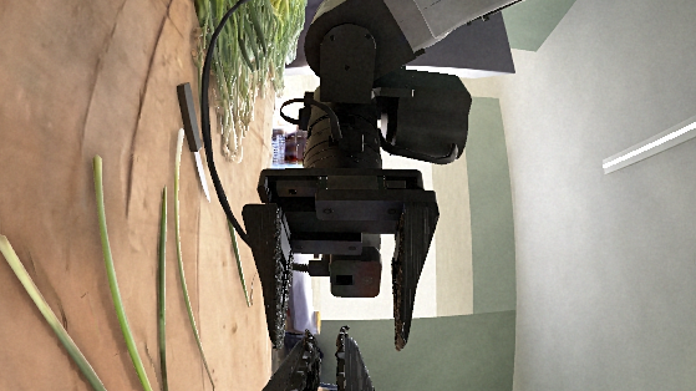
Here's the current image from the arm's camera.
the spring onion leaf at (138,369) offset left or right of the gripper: Left: 19.4 centimeters.
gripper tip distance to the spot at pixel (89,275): 23.8 centimeters.
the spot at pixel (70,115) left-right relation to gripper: Left.
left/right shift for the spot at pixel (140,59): Left: 21.5 centimeters.
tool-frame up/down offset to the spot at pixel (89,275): Down: 6.0 centimeters.
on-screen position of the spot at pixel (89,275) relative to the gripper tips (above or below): Above.
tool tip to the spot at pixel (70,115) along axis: 12.9 centimeters.
